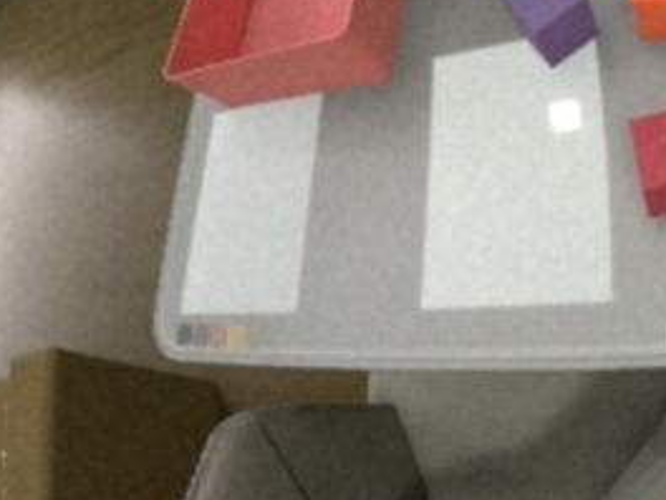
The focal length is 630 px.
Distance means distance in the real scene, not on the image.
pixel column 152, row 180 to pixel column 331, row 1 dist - 1.49 meters.
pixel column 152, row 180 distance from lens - 2.07 meters.
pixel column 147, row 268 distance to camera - 1.95 meters.
